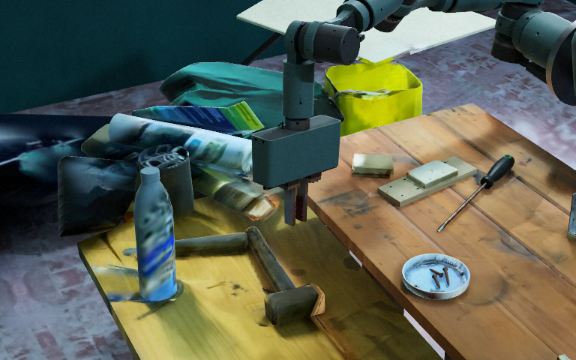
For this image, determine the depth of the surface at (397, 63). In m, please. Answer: 2.05
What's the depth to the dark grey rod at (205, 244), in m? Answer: 1.67
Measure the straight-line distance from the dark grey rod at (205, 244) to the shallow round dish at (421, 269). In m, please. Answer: 0.45
